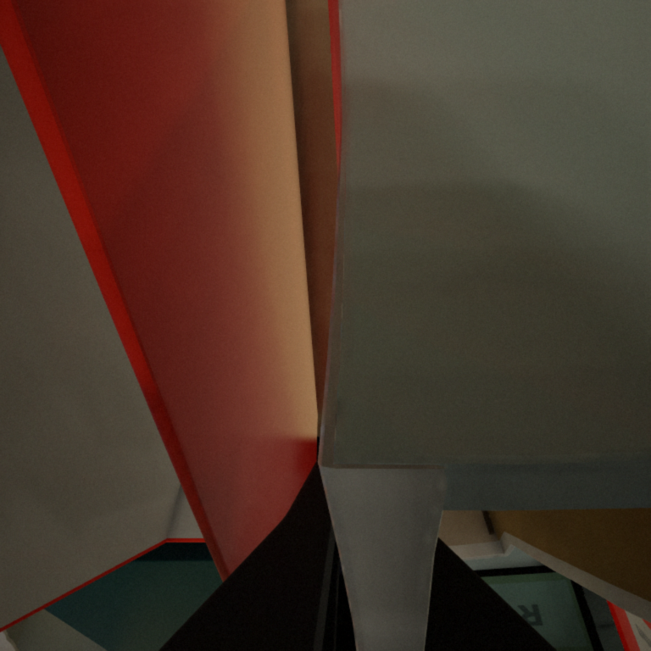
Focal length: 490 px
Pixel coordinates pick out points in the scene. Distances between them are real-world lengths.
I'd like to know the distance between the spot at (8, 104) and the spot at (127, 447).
203 millimetres

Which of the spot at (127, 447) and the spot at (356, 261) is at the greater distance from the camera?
The spot at (127, 447)

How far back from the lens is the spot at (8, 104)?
208 millimetres

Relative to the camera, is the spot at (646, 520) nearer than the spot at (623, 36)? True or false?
False

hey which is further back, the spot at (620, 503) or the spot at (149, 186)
The spot at (149, 186)

